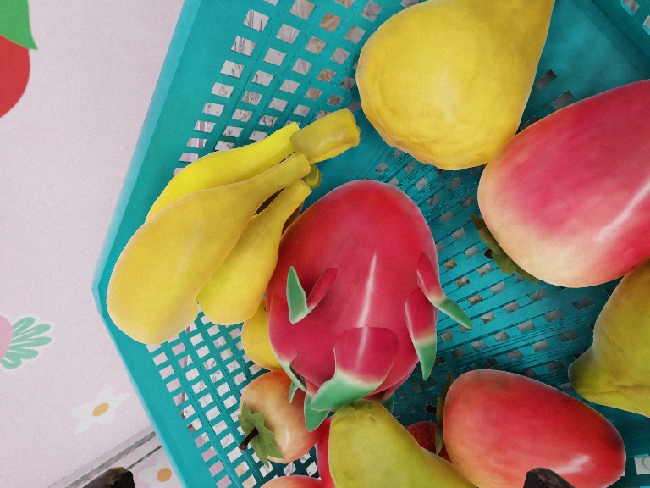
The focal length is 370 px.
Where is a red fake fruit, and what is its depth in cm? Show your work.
Pixel: (536, 214)
Edge pixels: (560, 109), (560, 286)
Apparent size = 286 - 109 = 177 px
True size: about 6.0 cm
Depth = focal length * true size / apparent size = 370 * 6.0 / 177 = 12.5 cm
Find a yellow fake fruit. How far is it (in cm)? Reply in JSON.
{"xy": [445, 55], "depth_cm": 11.6}
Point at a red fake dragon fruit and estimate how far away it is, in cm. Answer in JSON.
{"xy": [355, 253], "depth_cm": 14.9}
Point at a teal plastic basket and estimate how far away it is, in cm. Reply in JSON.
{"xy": [217, 25], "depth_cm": 12.8}
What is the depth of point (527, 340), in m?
0.18
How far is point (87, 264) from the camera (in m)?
0.34
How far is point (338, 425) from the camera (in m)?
0.16
